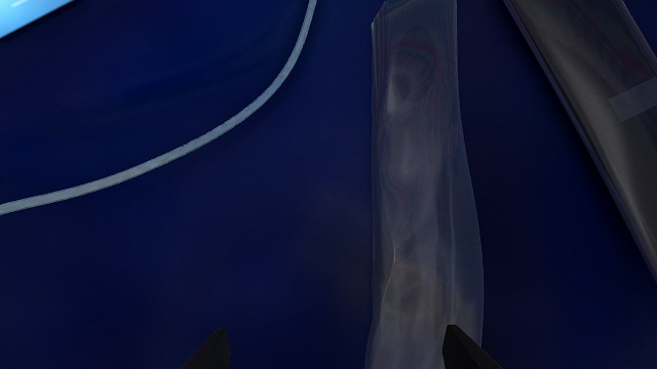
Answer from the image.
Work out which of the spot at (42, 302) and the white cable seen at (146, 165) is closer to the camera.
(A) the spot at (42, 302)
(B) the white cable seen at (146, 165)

(B) the white cable seen at (146, 165)

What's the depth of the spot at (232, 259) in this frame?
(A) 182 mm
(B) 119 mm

(A) 182 mm

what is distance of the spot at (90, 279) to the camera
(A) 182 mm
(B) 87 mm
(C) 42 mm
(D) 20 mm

(A) 182 mm

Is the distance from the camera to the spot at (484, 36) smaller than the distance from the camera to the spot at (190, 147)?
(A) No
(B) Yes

(A) No

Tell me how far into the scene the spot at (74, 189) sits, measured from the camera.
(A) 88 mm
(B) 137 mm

(B) 137 mm

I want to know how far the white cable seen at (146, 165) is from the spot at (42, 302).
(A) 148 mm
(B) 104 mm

(B) 104 mm

